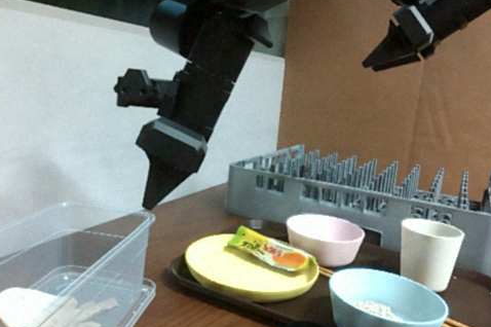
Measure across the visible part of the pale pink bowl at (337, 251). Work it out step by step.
Physical size ≈ 10.6 cm
Edge pixels: (289, 240), (361, 240)
Apparent size = 361 − 289 = 72 px
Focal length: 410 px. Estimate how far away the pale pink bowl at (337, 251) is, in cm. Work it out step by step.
Distance from the camera = focal length × physical size / apparent size = 410 × 10.6 / 72 = 60.4 cm
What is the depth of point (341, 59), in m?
1.249
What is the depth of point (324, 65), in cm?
128.1
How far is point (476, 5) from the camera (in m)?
0.581
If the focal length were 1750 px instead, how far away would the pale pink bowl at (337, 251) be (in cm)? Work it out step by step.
Distance from the camera = focal length × physical size / apparent size = 1750 × 10.6 / 72 = 257.6 cm
